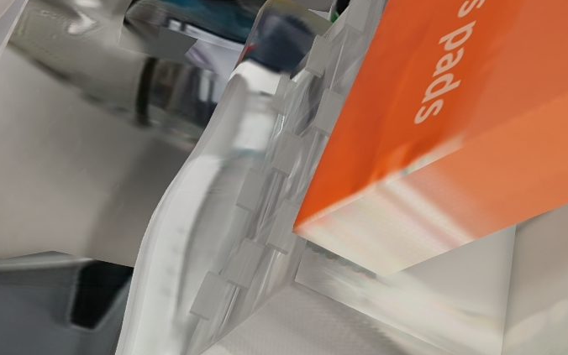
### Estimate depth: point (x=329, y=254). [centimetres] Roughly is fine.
roughly 44 cm

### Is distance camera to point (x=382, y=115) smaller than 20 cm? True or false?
false

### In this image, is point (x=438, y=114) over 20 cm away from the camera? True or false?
true

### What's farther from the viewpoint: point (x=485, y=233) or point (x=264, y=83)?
point (x=264, y=83)

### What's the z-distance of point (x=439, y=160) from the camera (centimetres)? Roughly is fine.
roughly 36 cm

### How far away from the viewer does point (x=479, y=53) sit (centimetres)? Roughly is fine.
roughly 39 cm

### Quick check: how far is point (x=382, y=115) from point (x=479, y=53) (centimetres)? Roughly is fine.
roughly 5 cm

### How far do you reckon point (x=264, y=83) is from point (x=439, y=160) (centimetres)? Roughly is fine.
roughly 28 cm

